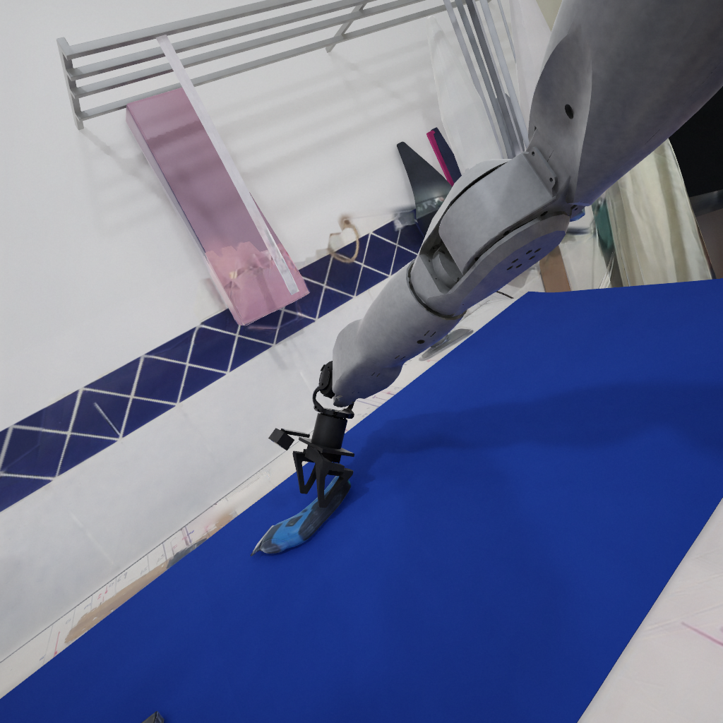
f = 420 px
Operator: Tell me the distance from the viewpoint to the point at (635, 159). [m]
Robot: 0.306 m.
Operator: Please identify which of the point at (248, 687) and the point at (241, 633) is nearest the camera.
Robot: The point at (248, 687).
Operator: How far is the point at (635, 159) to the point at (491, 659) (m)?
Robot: 0.475 m.
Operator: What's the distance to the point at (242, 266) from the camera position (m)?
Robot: 0.912 m.
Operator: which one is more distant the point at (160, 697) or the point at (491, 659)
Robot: The point at (160, 697).
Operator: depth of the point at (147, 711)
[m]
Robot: 0.574 m.
